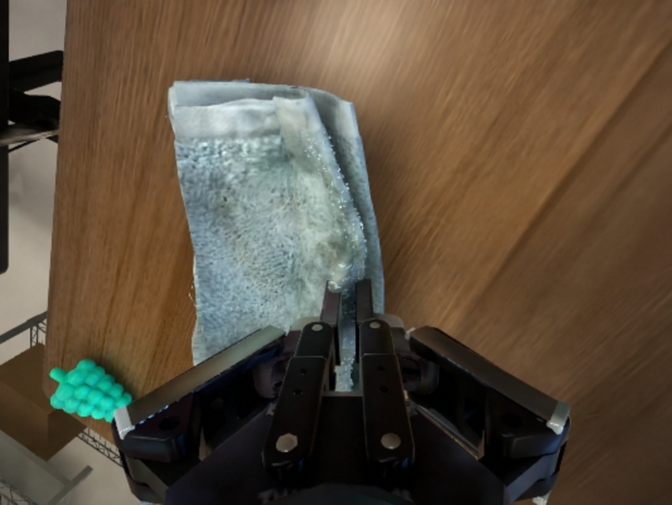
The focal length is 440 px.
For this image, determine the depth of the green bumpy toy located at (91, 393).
About 0.369 m from the camera.
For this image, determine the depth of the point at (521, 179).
About 0.202 m from the camera.
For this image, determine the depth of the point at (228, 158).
About 0.198 m from the camera.
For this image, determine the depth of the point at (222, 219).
About 0.213 m from the camera.
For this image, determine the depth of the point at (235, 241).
About 0.218 m from the camera.
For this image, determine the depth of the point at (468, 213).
About 0.219 m from the camera.
